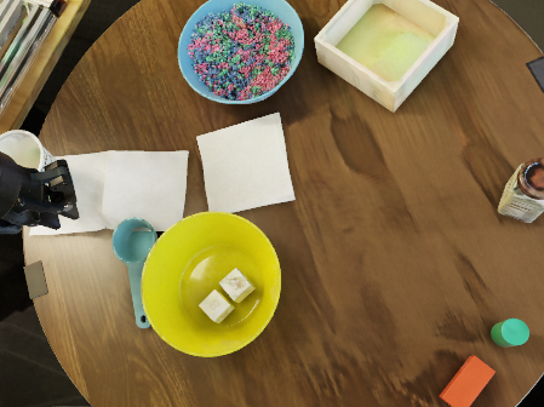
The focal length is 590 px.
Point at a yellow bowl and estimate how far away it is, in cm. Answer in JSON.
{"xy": [185, 284], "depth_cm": 78.9}
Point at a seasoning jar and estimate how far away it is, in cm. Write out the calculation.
Position in the image: (510, 198)
Edge pixels: (506, 183), (537, 216)
Apparent size = √((537 − 506)² + (216 − 183)²) = 45 px
Actual size ≈ 5.2 cm
Distance = focal length × actual size ÷ apparent size = 590 × 5.2 ÷ 45 = 68.2 cm
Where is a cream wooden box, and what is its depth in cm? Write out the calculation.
Position in the image: (398, 41)
Edge pixels: (341, 8), (431, 69)
Apparent size = √((431 − 341)² + (69 − 8)²) = 109 px
Actual size ≈ 14.4 cm
Distance = focal length × actual size ÷ apparent size = 590 × 14.4 ÷ 109 = 77.9 cm
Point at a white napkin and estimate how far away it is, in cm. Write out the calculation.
Position in the image: (236, 178)
Edge pixels: (203, 172), (287, 156)
Apparent size = √((287 − 203)² + (172 − 156)²) = 86 px
Actual size ≈ 11.9 cm
Distance = focal length × actual size ÷ apparent size = 590 × 11.9 ÷ 86 = 81.6 cm
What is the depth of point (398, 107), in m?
0.802
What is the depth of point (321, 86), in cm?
83.8
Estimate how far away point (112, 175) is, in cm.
85.0
